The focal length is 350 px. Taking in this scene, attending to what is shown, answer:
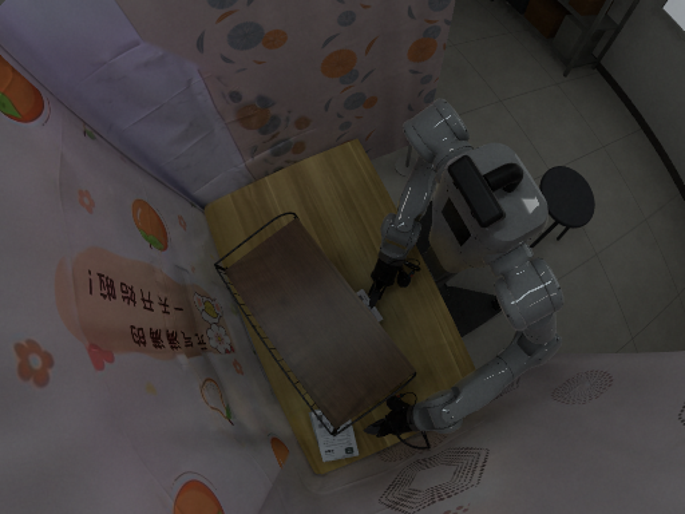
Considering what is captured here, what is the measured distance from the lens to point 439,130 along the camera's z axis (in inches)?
26.53

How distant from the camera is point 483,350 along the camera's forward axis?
5.607ft

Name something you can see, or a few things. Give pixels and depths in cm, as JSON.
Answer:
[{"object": "rack", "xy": [339, 340], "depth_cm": 64.0}, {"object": "stool", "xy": [567, 208], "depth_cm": 139.0}]

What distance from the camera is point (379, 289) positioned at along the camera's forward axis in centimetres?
95.5

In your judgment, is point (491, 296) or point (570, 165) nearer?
point (491, 296)

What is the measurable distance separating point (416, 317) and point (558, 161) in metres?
1.686

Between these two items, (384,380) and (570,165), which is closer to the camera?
(384,380)

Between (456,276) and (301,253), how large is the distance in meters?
1.331

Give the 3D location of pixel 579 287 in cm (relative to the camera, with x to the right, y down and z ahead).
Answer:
(140.4, 17.8, 173.7)

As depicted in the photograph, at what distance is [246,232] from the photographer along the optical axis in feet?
3.838

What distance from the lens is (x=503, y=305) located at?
60.3 cm

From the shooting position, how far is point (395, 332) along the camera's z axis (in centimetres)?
105.3

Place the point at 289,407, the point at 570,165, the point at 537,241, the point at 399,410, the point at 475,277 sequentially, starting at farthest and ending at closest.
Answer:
the point at 570,165 → the point at 475,277 → the point at 537,241 → the point at 289,407 → the point at 399,410

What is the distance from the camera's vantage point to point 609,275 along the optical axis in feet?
5.690

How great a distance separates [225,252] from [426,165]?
0.715 m

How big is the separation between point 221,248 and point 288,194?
29.8 centimetres

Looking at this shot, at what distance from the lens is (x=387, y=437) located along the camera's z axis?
3.200 ft

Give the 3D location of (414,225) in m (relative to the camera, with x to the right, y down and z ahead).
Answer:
(0.192, -0.084, 0.925)
